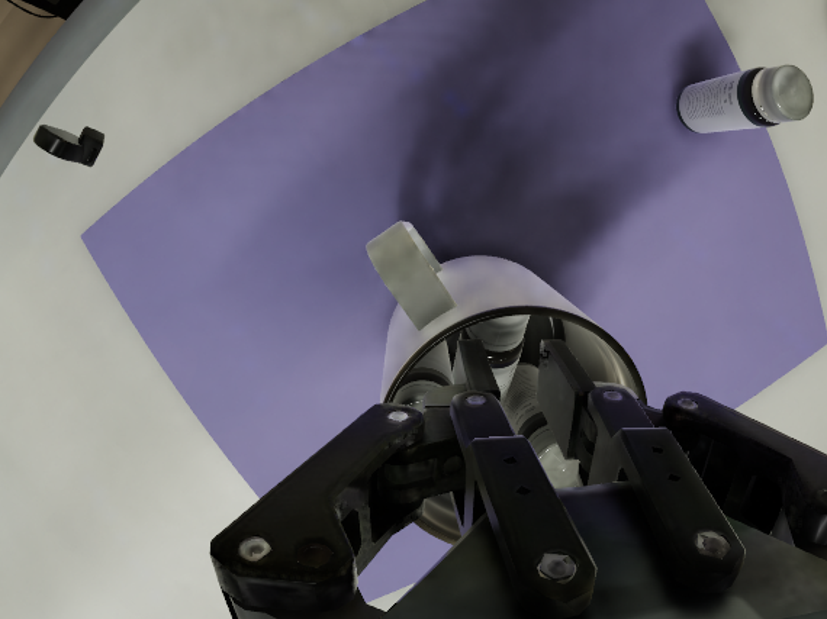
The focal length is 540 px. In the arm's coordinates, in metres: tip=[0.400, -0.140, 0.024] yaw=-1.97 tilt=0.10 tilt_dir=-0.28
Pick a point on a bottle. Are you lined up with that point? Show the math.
Bottle: at (729, 110)
Going straight down, the gripper lands at: (499, 349)
Offset right in the picture: about 0.095 m
Offset up in the picture: about 0.093 m
Picture right, in the arm's axes = (cos(yaw), sin(yaw)) = (cos(-1.97), sin(-1.97)) = (-0.389, -0.921)
Picture up, in the arm's axes = (-sin(yaw), cos(yaw)) = (0.921, -0.389)
Move = offset right * picture right + offset up * picture up = 0.095 * (-0.389, -0.921) + 0.093 * (0.921, -0.389) = (0.049, -0.124) m
New position = tip + move = (0.400, -0.140) + (0.049, -0.124) = (0.449, -0.264) m
Length of the move = sqrt(0.049^2 + (-0.124)^2) = 0.133 m
Lined up (within 0.02 m)? 0.133 >= 0.02, so no
